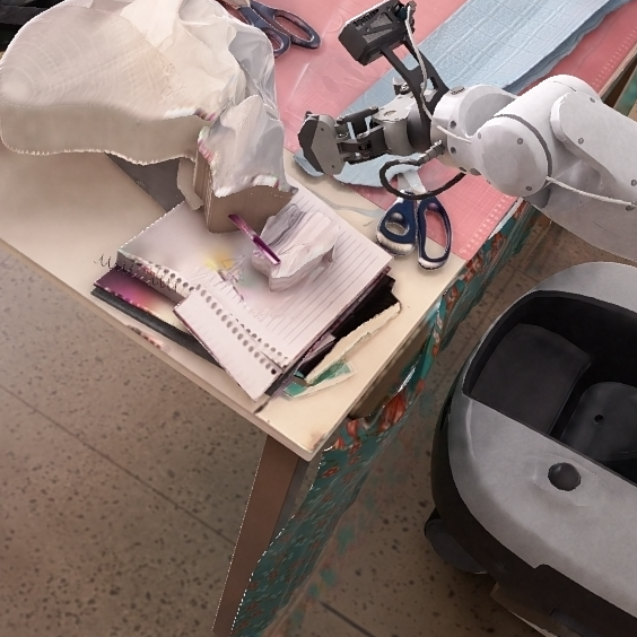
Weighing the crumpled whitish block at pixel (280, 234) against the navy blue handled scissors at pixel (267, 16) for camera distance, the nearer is the crumpled whitish block.
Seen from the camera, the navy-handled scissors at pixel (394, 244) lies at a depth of 4 feet.
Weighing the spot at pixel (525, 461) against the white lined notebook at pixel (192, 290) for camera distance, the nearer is the white lined notebook at pixel (192, 290).
